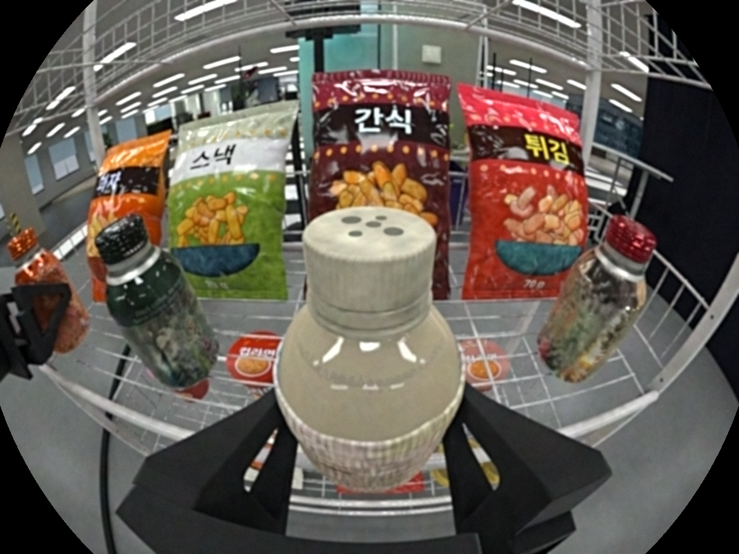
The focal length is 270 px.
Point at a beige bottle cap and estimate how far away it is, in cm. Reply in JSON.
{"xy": [351, 288], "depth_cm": 5.0}
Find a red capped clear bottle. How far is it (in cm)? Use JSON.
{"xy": [588, 296], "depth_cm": 13.4}
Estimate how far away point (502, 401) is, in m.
0.731
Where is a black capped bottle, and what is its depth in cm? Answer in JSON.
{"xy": [163, 331], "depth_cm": 13.2}
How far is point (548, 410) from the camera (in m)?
0.680
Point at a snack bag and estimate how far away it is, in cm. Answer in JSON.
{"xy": [533, 255], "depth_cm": 22.2}
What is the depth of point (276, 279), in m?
0.251
